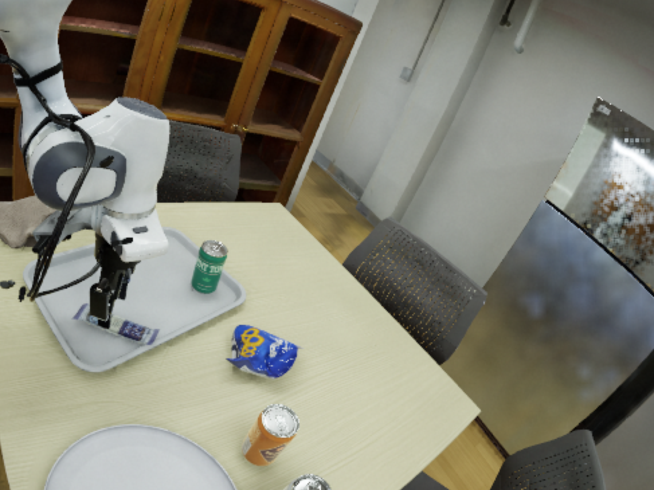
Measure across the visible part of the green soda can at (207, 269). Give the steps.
Real span ≈ 11.4 cm
Opposite edges: (200, 293), (216, 241)
Apparent span = sqrt((216 - 200)^2 + (293 - 241)^2) = 54 px
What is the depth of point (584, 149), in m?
1.206
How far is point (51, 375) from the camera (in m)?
0.487
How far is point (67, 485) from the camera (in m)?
0.362
